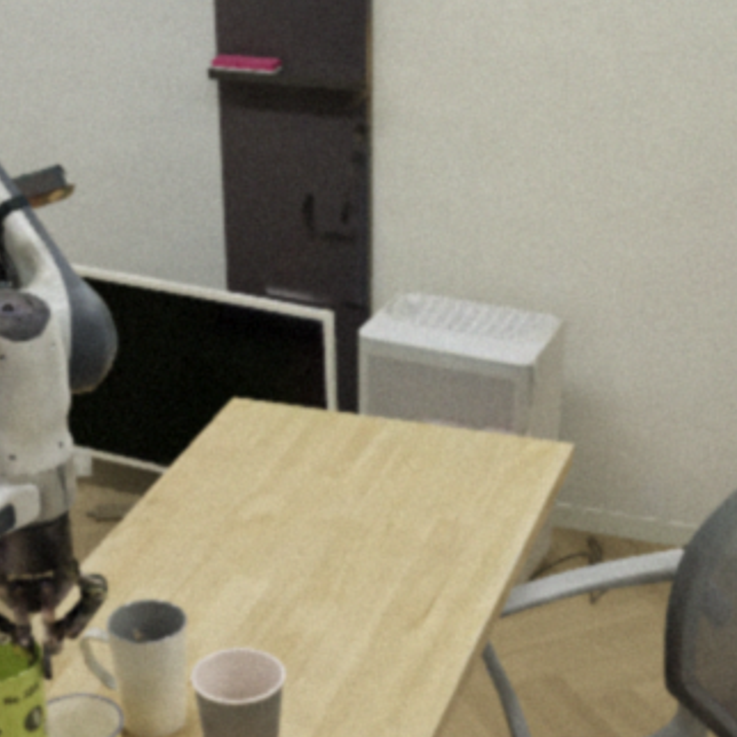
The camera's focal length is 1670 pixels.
Query: Need depth of the green cup @ <14, 731> from the camera. Give it in m.
Result: 1.46 m.
Query: Now find how far the green cup @ <14, 731> is from the gray cup @ <255, 678>. Give it in m.
Result: 0.28 m.
Query: Okay, the gray cup @ <255, 678> versus pixel <525, 335>: which one's closer to the camera?
Result: The gray cup @ <255, 678>.
Query: Work out which of pixel <30, 653> and pixel <62, 191> is closer to the camera.
Result: Pixel <30, 653>.
Query: For this image, determine the depth of pixel <387, 200>. Give it in m.
Result: 3.35 m.
